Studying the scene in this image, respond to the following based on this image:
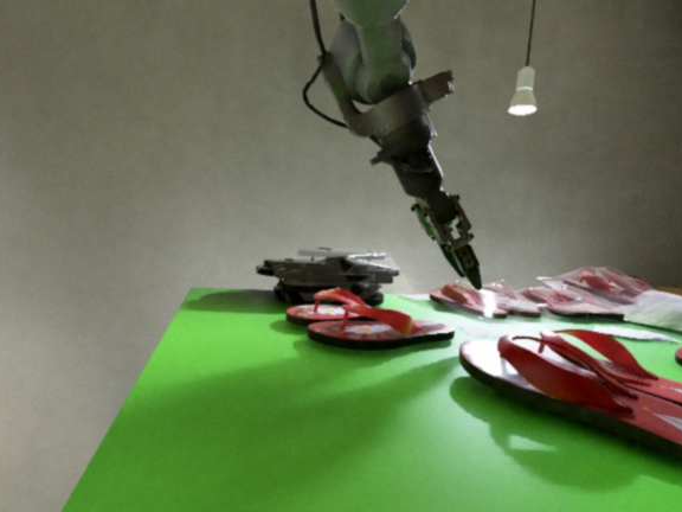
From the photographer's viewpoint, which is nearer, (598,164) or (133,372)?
(133,372)

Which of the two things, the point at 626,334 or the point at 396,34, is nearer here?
the point at 396,34

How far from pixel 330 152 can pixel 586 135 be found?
3.372 ft

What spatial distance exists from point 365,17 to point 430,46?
97.1cm

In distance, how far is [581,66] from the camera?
135.9cm

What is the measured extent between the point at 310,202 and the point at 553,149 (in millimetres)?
940

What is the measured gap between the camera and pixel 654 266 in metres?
1.582

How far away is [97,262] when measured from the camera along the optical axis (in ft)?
3.024

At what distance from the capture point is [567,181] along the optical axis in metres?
1.382

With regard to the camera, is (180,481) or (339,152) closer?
(180,481)

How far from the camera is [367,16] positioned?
1.080 feet

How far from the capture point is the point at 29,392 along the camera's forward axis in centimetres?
90.0

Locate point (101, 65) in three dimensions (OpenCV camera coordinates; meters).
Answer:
(-0.558, -0.443, 0.891)

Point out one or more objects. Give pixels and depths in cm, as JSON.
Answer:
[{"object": "red flip flop", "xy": [666, 418], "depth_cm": 22.1}]

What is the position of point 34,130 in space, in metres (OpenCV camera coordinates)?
(-0.686, -0.280, 0.862)

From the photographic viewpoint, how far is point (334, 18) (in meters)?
1.054

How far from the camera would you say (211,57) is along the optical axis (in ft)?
3.160

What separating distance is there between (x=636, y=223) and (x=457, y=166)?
91.7cm
